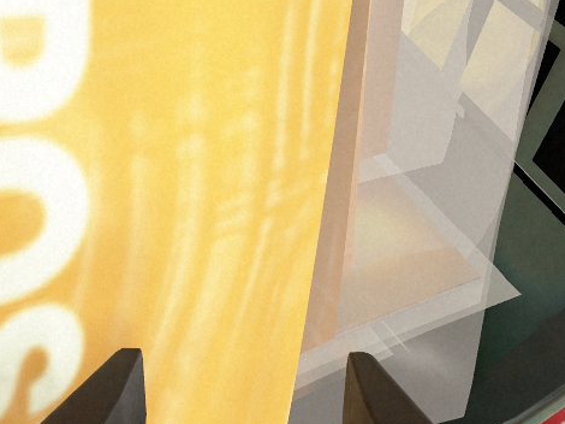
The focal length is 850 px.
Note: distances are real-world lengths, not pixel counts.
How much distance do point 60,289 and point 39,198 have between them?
0.63 inches

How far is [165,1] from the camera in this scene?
0.112 m

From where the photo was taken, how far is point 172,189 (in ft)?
0.415

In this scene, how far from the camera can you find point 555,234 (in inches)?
9.15

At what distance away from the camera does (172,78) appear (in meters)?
0.118

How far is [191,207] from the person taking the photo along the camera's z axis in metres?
0.131

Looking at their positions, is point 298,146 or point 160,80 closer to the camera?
point 160,80

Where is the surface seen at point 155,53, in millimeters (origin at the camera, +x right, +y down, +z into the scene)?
(-17, -21, 114)

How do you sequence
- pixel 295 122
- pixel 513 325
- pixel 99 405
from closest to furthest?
pixel 99 405, pixel 295 122, pixel 513 325

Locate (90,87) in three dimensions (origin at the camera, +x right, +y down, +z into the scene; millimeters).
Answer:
(-25, -16, 110)

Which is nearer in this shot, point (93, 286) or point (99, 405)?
point (99, 405)

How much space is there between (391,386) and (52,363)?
54 millimetres

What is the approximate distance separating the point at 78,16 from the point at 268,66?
1.39 inches

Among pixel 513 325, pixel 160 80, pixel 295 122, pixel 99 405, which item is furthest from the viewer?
pixel 513 325

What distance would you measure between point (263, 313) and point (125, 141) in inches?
2.11

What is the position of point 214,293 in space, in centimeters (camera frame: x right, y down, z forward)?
(-1.1, 1.4, 14.4)

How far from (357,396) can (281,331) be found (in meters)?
0.065

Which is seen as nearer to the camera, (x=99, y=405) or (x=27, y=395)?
(x=99, y=405)

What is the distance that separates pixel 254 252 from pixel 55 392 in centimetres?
4.0

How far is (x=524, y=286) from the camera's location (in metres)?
0.239

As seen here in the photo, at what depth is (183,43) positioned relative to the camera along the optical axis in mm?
117

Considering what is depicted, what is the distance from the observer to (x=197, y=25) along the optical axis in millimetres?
117

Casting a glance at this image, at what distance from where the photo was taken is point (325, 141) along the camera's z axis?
0.151 meters
